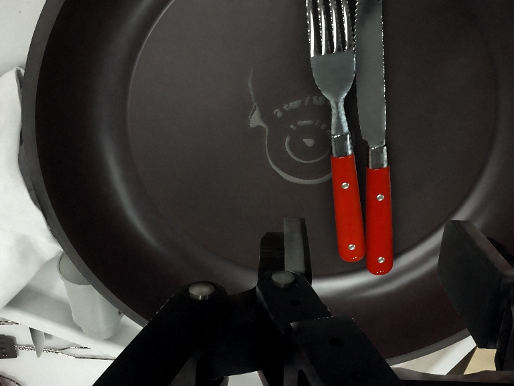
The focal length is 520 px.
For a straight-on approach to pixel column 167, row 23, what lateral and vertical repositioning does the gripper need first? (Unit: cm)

Approximately 9.0 centimetres left and 6.0 centimetres up.

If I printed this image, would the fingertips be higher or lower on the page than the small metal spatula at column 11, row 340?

The fingertips are higher in the image.

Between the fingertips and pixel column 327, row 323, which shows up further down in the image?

Pixel column 327, row 323 is further down in the image.

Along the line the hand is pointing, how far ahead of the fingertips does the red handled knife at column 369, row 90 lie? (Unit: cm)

I'd say 15.4 centimetres.

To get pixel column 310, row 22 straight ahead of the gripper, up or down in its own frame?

For pointing at pixel column 310, row 22, the required vertical shift in the end effector's frame is up.

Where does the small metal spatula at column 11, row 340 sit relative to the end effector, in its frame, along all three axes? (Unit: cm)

Shift 25.1 centimetres left, 20.0 centimetres down and 21.2 centimetres forward.

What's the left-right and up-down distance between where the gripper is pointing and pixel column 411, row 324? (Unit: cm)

6.6 centimetres right and 13.6 centimetres down, roughly.

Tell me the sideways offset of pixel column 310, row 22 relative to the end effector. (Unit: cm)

1.1 centimetres left or so.

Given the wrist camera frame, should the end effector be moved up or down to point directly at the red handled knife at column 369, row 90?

Up.

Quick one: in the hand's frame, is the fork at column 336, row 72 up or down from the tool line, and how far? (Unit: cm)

Shift 3.5 centimetres up to line up.

